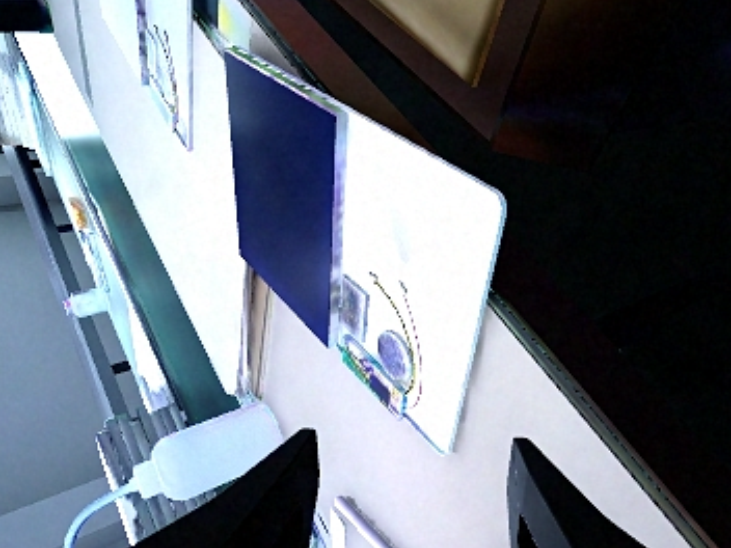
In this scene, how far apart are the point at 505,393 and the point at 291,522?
158 mm

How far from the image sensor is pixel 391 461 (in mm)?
351

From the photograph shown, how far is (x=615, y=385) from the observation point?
0.21 metres

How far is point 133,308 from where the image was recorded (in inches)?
45.68

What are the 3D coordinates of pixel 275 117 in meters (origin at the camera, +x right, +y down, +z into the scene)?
(-0.051, -0.089, 0.335)

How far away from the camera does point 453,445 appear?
0.935 feet

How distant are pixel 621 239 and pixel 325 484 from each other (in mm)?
775

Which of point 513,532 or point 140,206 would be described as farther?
point 140,206

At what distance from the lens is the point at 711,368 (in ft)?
2.95

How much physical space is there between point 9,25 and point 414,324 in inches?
39.68

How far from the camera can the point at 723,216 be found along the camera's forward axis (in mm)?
835

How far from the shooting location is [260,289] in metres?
0.47

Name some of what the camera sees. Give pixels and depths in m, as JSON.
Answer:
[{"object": "white squeeze bottle", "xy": [206, 443], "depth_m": 0.504}, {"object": "thin flat panel", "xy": [262, 293], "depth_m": 0.472}, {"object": "white stylus", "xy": [370, 534], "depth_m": 0.391}]

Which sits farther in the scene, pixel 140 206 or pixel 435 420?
pixel 140 206

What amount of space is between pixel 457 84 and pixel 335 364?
0.21 meters

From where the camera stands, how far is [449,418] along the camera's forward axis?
278mm

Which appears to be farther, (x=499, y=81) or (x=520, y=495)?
(x=499, y=81)

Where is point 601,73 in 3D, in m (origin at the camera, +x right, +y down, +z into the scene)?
(0.126, -0.106, 0.295)
